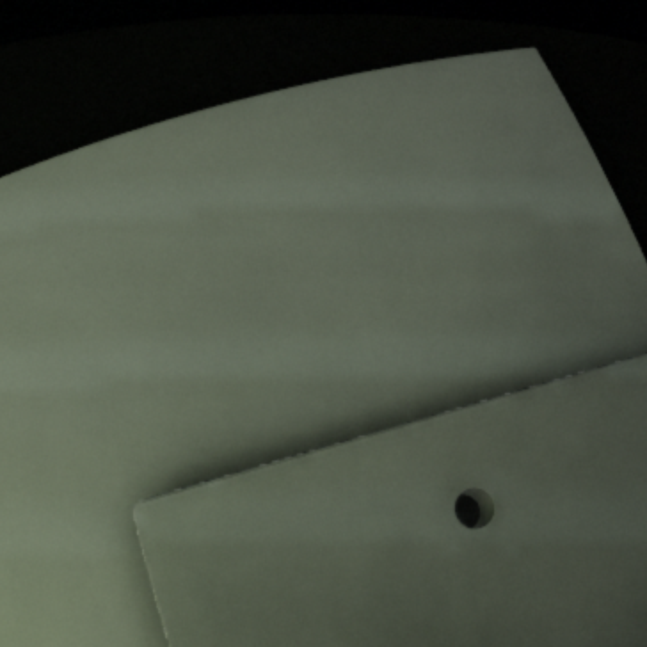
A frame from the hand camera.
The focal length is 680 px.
The point at [43, 125] has a depth from the camera of 20.5 cm.
The distance between the lens and the point at [438, 57] is 21.3 cm.
Between the point at [137, 283] and the point at [118, 585], the object deeper in the scene is the point at [137, 283].
The point at [231, 413] sits 16.5 cm from the camera.
The Euclidean distance from the point at [633, 391] to the point at [43, 125] measures 19.4 cm.
Between the point at [137, 283] and the point at [231, 413], the distance is 4.5 cm.
